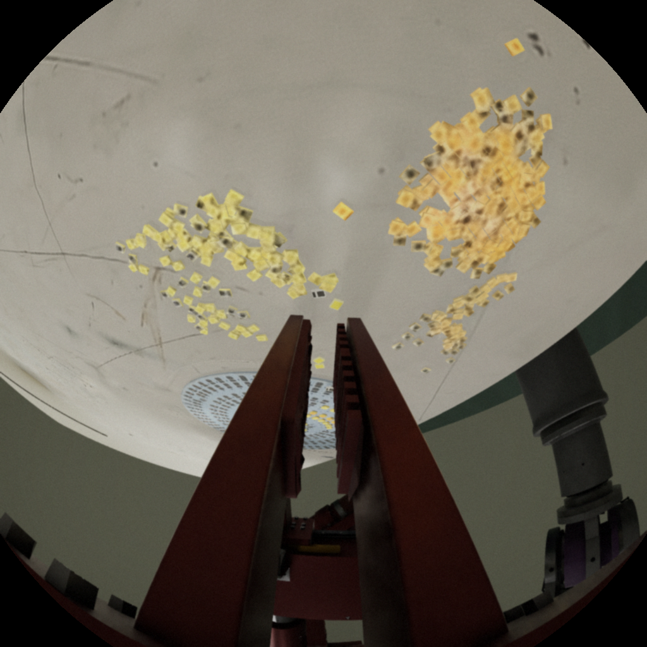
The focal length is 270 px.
To line up with the spot at (447, 359), the gripper must shift right.
The spot at (220, 387) lies to the gripper's left.
From the lens, the spot at (330, 441) is about seven inches away.
